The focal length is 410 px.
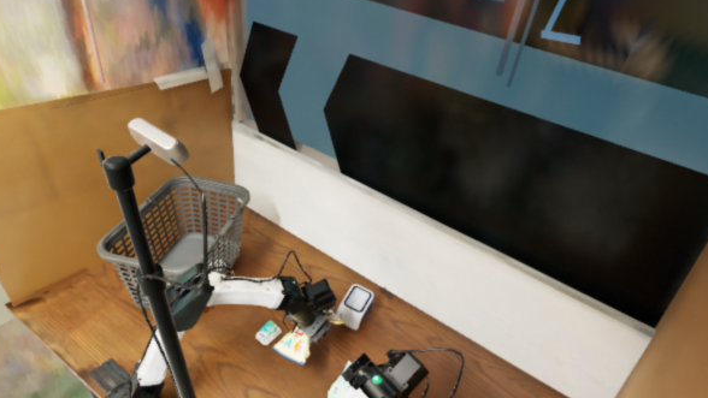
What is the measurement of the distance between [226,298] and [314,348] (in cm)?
47.2

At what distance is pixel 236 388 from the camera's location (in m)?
1.20

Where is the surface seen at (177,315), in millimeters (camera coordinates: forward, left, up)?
(907, 367, -246)

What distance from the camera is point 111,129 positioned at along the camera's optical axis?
1.33 m

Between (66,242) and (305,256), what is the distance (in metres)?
0.77

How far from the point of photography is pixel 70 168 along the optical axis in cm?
129.9

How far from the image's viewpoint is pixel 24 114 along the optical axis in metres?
1.15

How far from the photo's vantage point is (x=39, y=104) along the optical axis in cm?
116.2

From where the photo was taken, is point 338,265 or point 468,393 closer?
point 468,393

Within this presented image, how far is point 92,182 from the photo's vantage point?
4.485ft

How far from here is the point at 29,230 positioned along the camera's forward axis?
1293 millimetres

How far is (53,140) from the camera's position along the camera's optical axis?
4.030 feet

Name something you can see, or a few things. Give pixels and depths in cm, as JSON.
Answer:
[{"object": "grey plastic basket", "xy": [177, 263], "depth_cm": 152.6}]

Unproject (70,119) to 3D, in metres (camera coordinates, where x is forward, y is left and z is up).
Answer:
(1.236, 0.792, 0.224)

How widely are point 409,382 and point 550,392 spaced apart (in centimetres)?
73.4

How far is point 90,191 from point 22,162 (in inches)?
8.17

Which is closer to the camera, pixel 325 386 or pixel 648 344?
pixel 648 344

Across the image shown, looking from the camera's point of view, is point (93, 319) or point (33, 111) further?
point (93, 319)
